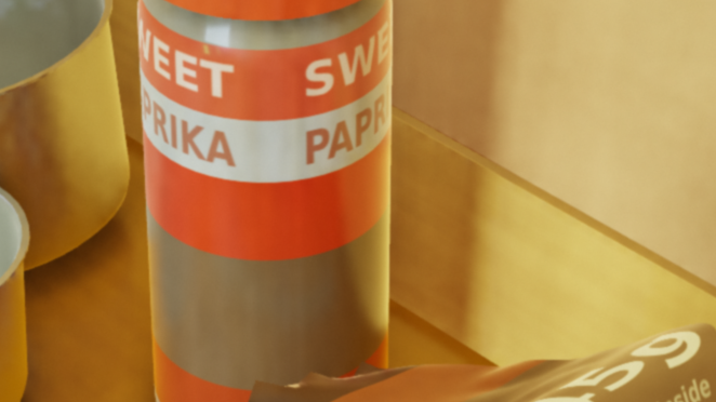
How much farther than pixel (210, 104) is pixel (61, 351) from the camera? Tell me briefly.
Answer:
The extra depth of pixel (61, 351) over pixel (210, 104) is 7.6 centimeters.
Does pixel (140, 308) lie farther from the camera than pixel (264, 138)? True or false?
Answer:
True
Say the depth of pixel (208, 269). Tell me briefly.
Answer:
From the lens, pixel (208, 269) is about 50.6 centimeters away.
What is the depth value of pixel (714, 309)? Tell me briefly.
Answer:
From the lens, pixel (714, 309) is about 50.5 centimeters away.
